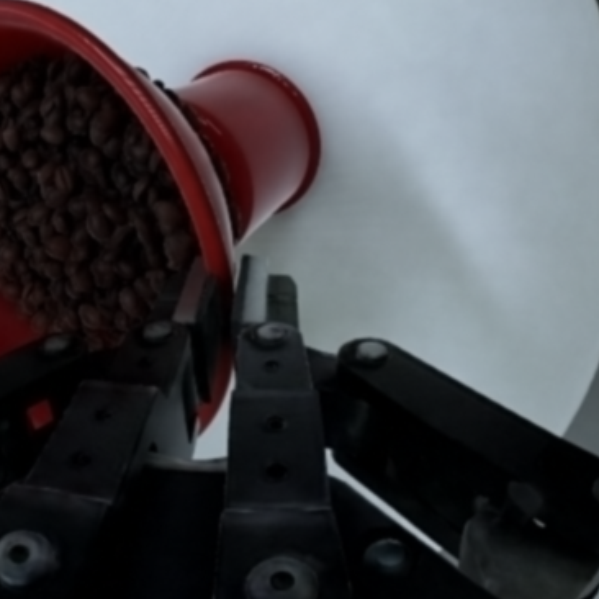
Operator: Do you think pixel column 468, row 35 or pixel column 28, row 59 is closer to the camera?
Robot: pixel column 28, row 59
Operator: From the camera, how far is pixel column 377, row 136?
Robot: about 26.9 centimeters
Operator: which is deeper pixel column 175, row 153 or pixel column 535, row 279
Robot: pixel column 535, row 279
